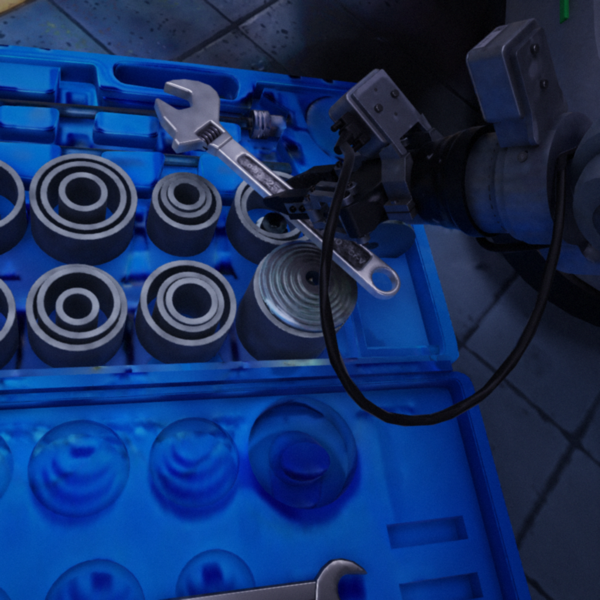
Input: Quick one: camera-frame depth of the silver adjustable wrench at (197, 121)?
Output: 58.4 centimetres
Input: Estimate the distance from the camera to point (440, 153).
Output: 44.2 centimetres
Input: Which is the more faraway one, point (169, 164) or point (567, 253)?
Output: Point (169, 164)
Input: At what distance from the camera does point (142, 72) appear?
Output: 74.0 centimetres
